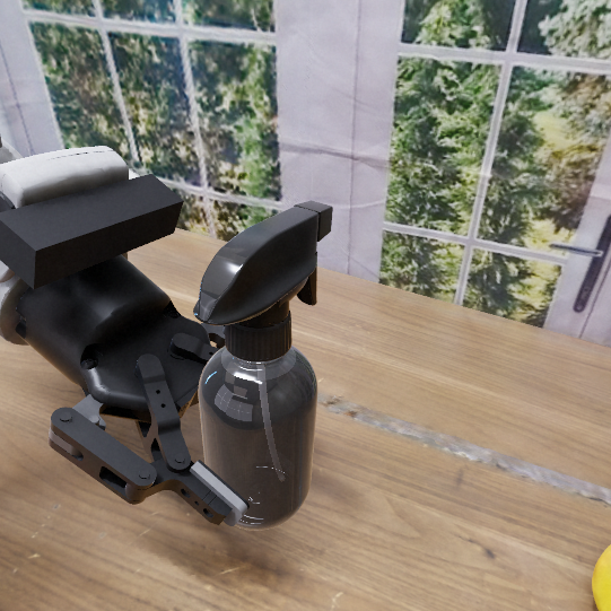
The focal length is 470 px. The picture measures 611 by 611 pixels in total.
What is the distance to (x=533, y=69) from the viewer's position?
0.49 meters

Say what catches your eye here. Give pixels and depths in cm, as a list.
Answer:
- spray bottle (258, 450): 23.2 cm

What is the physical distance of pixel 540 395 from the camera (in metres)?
0.47

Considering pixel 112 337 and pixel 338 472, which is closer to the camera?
pixel 112 337

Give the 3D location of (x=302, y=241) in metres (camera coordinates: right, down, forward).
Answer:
(-0.001, -0.030, 0.227)

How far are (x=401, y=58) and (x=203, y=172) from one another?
32.5 centimetres

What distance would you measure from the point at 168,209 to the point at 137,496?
0.16 meters

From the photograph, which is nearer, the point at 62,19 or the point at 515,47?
the point at 515,47

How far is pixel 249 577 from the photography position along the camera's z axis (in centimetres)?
30.2

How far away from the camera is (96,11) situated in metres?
0.68

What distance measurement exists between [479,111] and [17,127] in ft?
2.31

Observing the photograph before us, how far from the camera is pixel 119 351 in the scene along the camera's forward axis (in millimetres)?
279

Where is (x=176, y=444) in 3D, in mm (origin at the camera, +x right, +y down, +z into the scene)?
(-68, 75, 253)

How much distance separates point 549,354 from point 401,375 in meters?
0.20

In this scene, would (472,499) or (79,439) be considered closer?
(79,439)

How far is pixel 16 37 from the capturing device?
74.8 centimetres

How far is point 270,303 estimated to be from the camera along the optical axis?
0.20 meters

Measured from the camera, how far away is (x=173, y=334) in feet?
0.99
